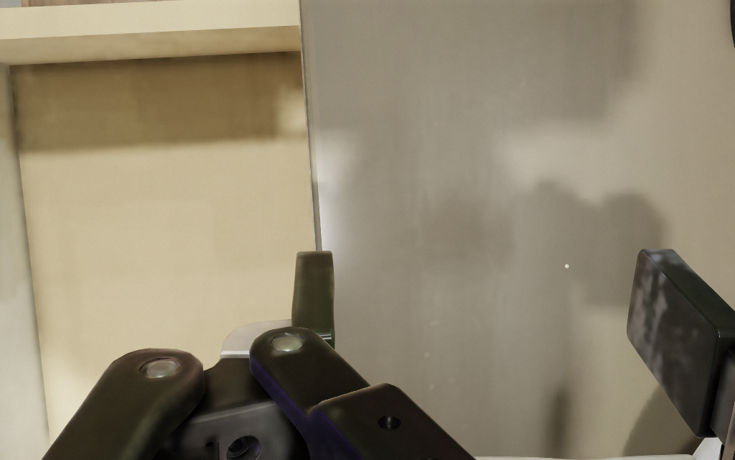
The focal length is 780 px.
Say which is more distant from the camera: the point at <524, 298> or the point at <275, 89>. point at <275, 89>
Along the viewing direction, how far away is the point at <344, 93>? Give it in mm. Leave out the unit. 246
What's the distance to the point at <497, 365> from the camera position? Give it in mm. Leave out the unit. 261
